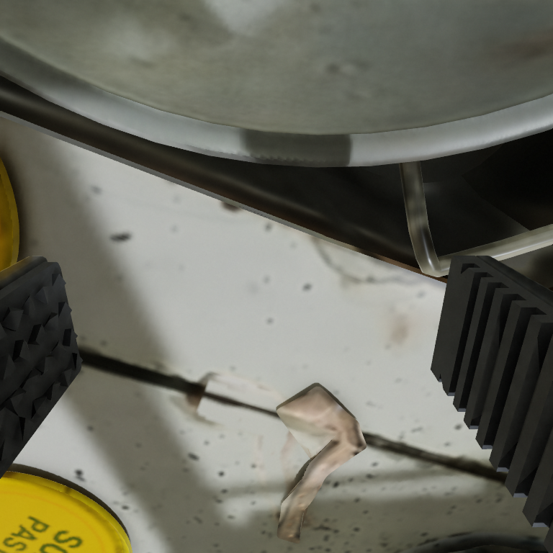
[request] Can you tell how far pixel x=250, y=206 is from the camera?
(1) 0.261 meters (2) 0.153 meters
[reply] (2)
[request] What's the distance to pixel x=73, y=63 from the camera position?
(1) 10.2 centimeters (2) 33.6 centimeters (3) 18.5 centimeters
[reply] (1)
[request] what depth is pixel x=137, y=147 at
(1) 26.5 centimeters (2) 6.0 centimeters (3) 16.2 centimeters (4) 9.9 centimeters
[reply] (3)
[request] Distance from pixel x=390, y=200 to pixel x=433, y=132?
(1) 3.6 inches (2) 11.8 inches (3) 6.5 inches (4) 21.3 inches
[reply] (3)
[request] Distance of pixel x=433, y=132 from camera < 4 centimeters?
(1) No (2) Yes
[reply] (1)
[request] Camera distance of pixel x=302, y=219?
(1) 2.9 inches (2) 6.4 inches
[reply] (2)
